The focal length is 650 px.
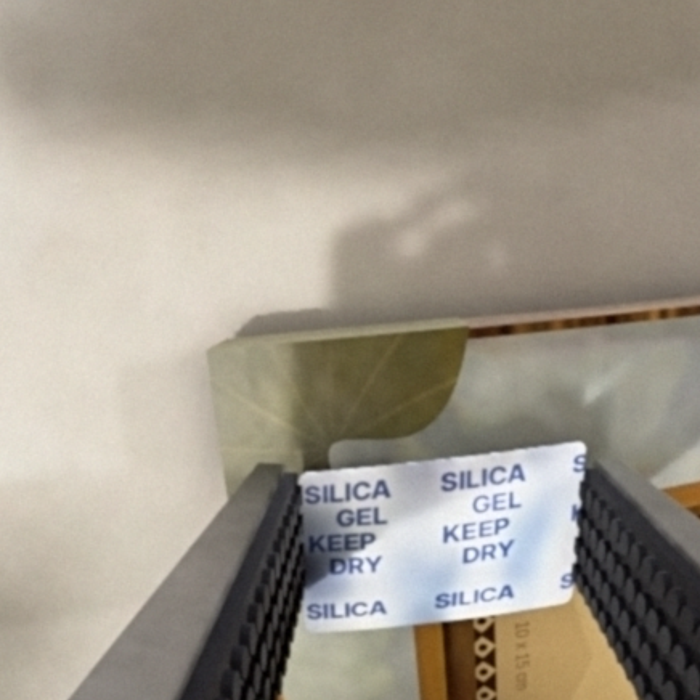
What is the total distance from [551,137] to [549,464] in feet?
0.231

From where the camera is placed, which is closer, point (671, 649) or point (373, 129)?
point (671, 649)

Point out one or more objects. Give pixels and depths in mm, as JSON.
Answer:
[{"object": "silica gel packet", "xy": [461, 525], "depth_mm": 94}]

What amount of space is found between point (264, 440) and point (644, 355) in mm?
73

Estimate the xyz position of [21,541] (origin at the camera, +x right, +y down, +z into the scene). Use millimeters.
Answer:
(-82, 49, 143)

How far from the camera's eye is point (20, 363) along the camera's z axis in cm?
13.6

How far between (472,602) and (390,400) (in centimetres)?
3.8

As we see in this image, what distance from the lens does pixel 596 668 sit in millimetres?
132

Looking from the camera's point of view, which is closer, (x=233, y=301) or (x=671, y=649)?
(x=671, y=649)

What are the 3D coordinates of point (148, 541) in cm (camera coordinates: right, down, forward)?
(-4.7, 4.5, 14.1)

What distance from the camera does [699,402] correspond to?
0.371ft

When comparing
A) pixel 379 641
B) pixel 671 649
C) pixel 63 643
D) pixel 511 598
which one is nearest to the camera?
pixel 671 649

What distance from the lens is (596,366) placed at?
0.113 meters

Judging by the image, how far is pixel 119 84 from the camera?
4.98 inches

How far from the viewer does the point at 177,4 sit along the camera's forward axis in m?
0.124

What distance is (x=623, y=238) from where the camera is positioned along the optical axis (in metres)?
0.127

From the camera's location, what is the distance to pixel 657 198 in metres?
0.126

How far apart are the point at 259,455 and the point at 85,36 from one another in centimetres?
9.9
